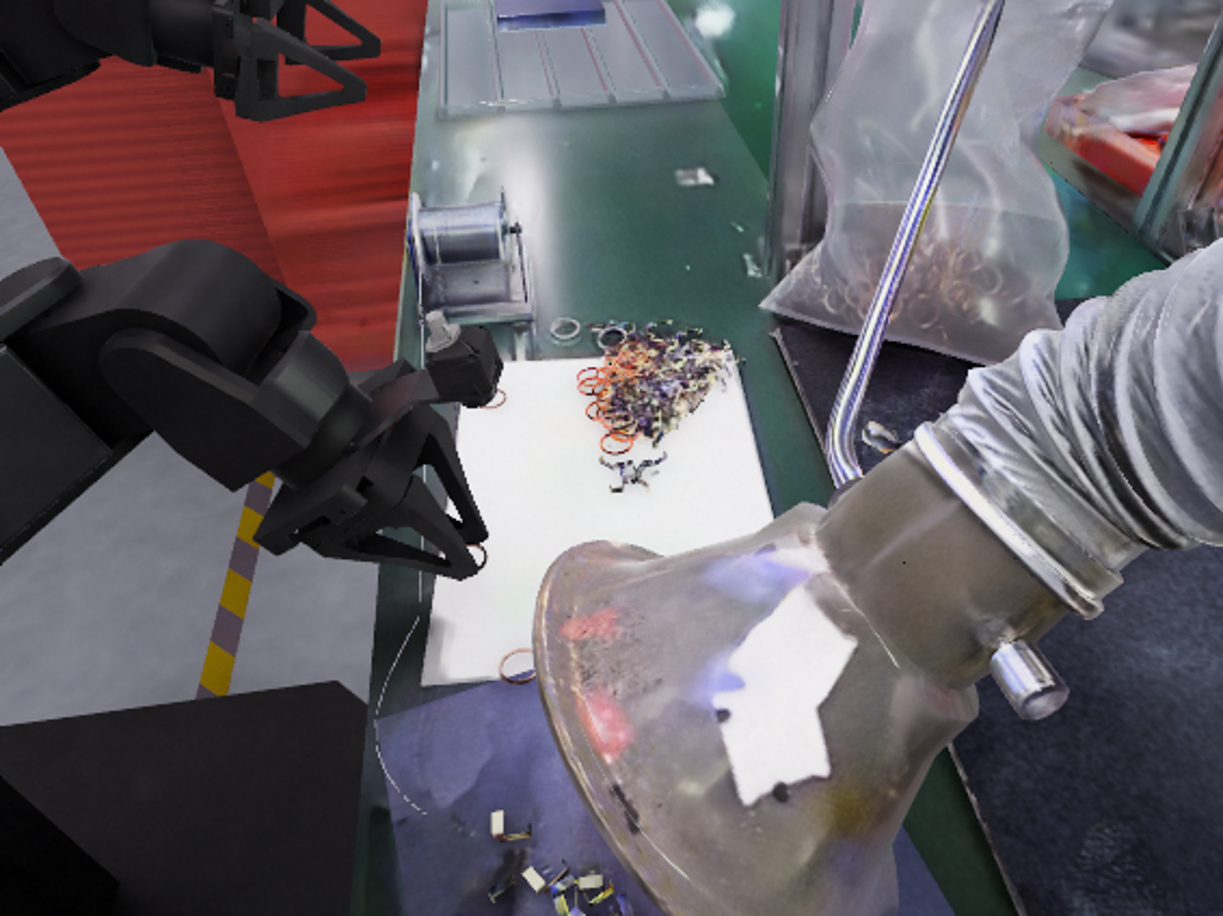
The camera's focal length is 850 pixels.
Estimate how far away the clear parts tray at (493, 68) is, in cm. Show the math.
Actual span ~ 36.4 cm
Edge pixels: (439, 60), (695, 45)
Span in pixels = sqrt((695 - 439)**2 + (60 - 45)**2) = 256 px
Depth = focal length * actual span / span in pixels = 850 * 36.4 / 256 = 120.9 cm
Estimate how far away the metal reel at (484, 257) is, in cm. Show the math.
Actual span ~ 9.5 cm
Edge pixels: (413, 265), (527, 253)
Span in pixels = sqrt((527 - 413)**2 + (265 - 253)**2) = 115 px
Depth = focal length * actual span / span in pixels = 850 * 9.5 / 115 = 70.2 cm
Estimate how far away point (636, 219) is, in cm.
85.8
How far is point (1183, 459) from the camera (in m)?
0.22
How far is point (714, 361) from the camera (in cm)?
67.1
